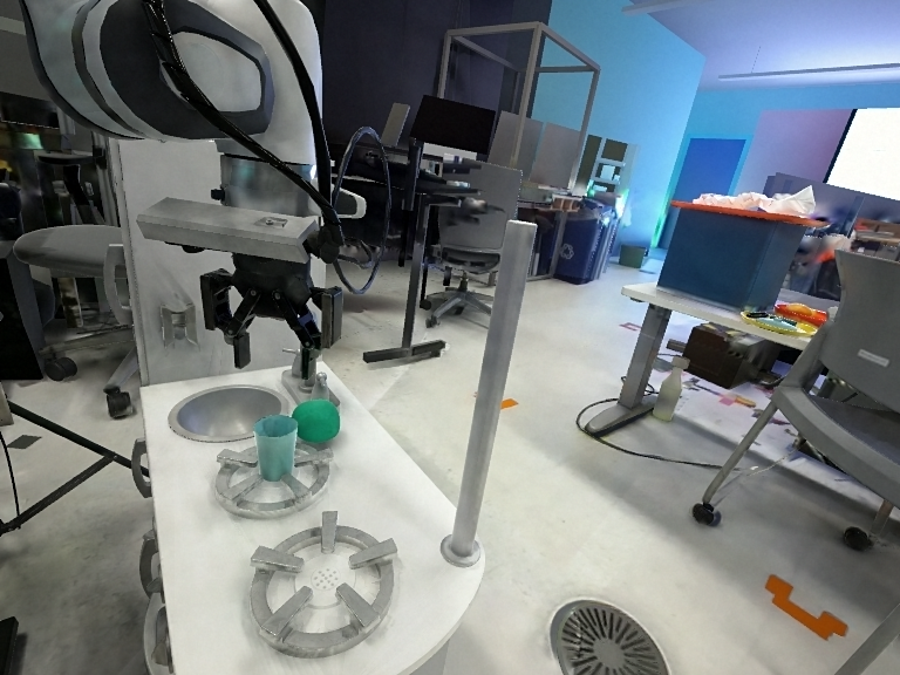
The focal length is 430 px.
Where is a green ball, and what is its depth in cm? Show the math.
Pixel: (320, 425)
Edges: (310, 399), (323, 441)
Size in pixels = sqrt((323 - 310)^2 + (441 - 399)^2) = 44 px
Physical size: about 6.2 cm
Depth = focal length * physical size / size in pixels = 430 * 6.2 / 44 = 60.6 cm
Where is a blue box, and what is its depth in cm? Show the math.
Pixel: (754, 266)
Edges: (670, 240), (786, 274)
Size in pixels = sqrt((786 - 670)^2 + (274 - 240)^2) = 121 px
Physical size: about 36.2 cm
Depth = focal length * physical size / size in pixels = 430 * 36.2 / 121 = 128.6 cm
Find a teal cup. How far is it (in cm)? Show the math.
Pixel: (273, 428)
Edges: (275, 414), (275, 481)
Size in pixels = 481 - 414 = 67 px
Physical size: about 7.9 cm
Depth = focal length * physical size / size in pixels = 430 * 7.9 / 67 = 50.7 cm
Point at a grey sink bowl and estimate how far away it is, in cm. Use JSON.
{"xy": [225, 420], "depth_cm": 71.3}
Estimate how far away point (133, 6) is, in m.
0.264
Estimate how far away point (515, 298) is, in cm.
36.4
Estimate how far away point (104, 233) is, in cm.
143.9
